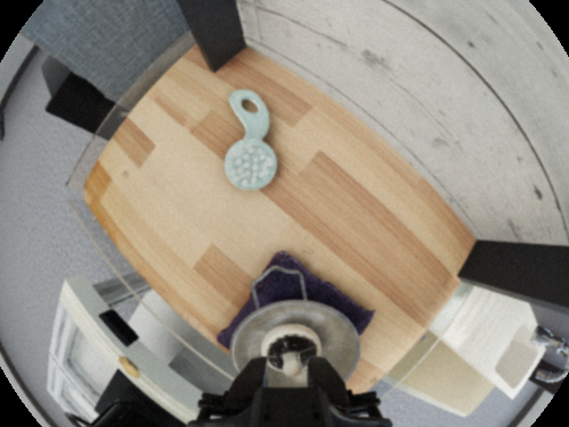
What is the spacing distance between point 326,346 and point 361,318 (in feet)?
0.128

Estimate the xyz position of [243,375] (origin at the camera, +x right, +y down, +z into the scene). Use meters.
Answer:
(-0.024, 0.094, 0.105)

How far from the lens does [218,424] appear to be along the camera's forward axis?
66mm

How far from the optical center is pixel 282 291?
0.173m

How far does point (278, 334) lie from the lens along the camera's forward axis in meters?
0.150

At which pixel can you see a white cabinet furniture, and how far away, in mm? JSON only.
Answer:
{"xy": [416, 394], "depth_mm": 248}

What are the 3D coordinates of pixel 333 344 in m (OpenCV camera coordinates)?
(0.041, 0.110, 0.162)

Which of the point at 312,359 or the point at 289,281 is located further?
the point at 289,281

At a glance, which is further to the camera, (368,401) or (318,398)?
(368,401)

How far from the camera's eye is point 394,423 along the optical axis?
66.1 centimetres

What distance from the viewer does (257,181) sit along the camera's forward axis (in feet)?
0.587

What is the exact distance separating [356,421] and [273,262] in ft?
0.421

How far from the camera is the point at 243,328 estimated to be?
0.147 metres

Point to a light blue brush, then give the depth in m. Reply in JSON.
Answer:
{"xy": [244, 169], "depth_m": 0.175}

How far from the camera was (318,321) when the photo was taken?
6.57 inches

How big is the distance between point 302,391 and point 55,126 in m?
1.686

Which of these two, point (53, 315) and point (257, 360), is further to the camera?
point (53, 315)

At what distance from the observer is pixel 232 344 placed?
0.466 feet

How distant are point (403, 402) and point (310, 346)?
1.081 metres
